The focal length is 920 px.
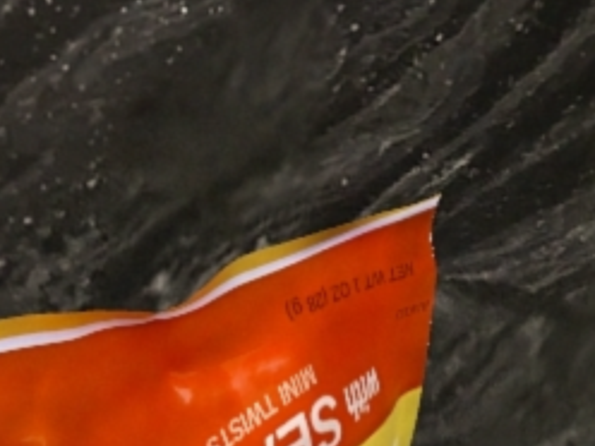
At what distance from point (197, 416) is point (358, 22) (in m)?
0.122

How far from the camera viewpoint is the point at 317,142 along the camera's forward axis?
0.776 ft

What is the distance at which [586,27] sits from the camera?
26.8cm

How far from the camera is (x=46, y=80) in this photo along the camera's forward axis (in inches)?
7.83

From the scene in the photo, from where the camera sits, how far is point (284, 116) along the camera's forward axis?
0.230m

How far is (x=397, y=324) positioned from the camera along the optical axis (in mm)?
185

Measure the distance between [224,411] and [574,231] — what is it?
167 mm

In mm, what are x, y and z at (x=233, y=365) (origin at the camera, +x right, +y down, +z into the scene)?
(-11, 24, 153)

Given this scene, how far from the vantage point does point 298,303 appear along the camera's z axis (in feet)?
0.532

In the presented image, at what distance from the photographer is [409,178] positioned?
0.253 meters

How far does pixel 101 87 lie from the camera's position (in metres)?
0.205

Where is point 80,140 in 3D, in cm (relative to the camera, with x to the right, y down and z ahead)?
(-5.0, -1.9, 20.6)

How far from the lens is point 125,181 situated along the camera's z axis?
21.4 cm

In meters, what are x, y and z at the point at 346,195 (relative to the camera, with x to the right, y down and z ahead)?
(0.012, -0.007, 0.245)
